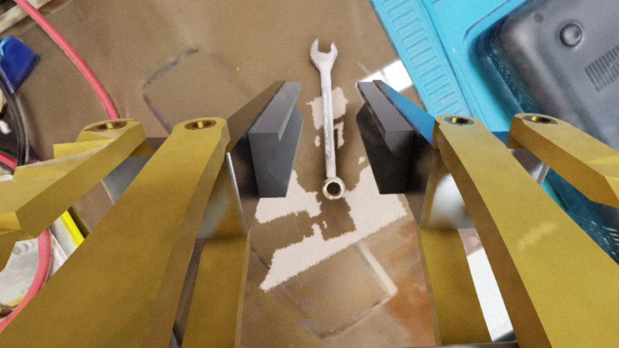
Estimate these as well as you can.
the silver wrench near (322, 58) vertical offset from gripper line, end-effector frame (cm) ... 1.7 up
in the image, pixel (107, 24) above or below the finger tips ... above
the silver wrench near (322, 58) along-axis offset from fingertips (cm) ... 4.2
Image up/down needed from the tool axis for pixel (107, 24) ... up
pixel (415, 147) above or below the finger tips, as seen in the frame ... below
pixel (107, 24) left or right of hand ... left
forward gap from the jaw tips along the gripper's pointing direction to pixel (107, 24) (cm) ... 5.4
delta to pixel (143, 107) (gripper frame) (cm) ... 11.7 left, 1.1 down, 3.6 forward
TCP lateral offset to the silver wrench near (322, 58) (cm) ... 0.3 left
